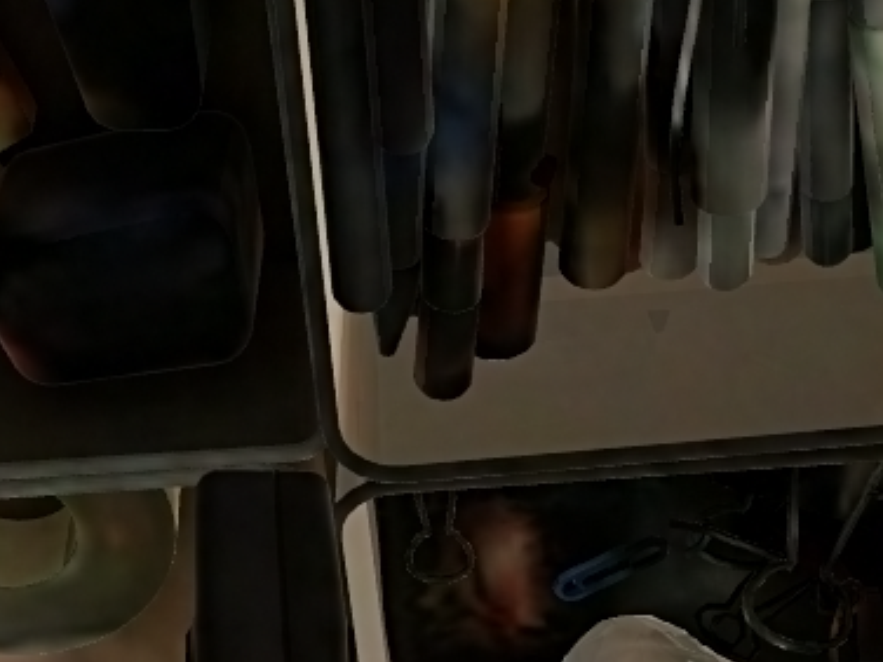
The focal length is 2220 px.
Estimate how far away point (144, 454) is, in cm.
33.4
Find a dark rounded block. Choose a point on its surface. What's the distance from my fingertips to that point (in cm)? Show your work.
Where the fingertips would meet: pixel (263, 565), depth: about 19.1 cm
Dark rounded block: pixel (92, 212), depth: about 32.6 cm
Forward = object depth - fingertip depth = 32.6 - 19.1 = 13.5 cm
Right of the fingertips: about -2.1 cm
Down from the fingertips: about -4.5 cm
Total distance = sqrt(forward^2 + right^2 + down^2) = sqrt(13.5^2 + (-2.1)^2 + (-4.5)^2) = 14.4 cm
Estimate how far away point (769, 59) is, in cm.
29.6
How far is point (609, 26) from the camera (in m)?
0.30
